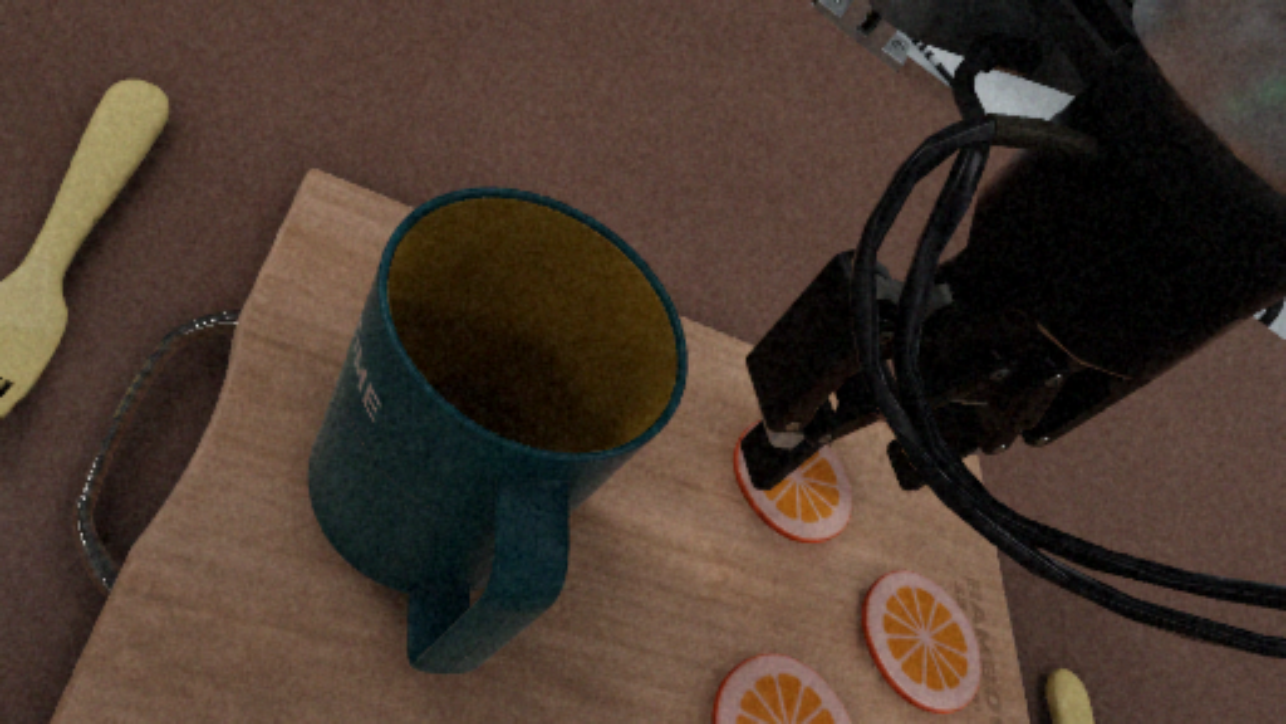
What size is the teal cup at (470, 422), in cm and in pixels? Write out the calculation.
Physical size ≈ 12.0 cm
Endpoints: (371, 579), (597, 221)
Size in the image = √((597 - 371)² + (579 - 221)²) = 423 px
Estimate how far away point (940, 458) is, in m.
0.21
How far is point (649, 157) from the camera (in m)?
0.48
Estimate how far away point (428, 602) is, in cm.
25.7
